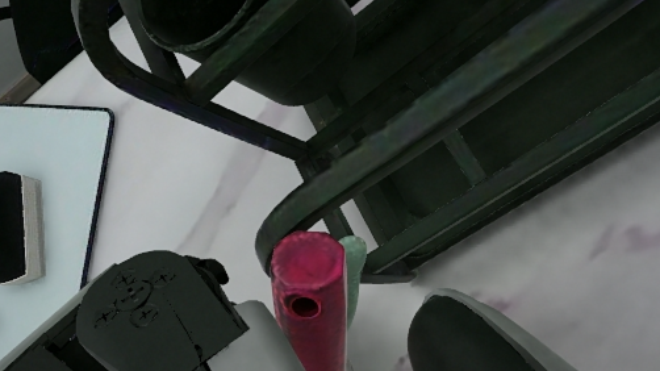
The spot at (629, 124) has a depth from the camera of 28.7 cm.
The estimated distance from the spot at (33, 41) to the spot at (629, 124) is 110.6 cm.
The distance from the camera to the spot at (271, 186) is 42.1 cm.
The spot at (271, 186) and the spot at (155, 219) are 12.7 cm apart.
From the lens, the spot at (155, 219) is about 47.5 cm away.
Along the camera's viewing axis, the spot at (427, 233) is 26.9 cm out.
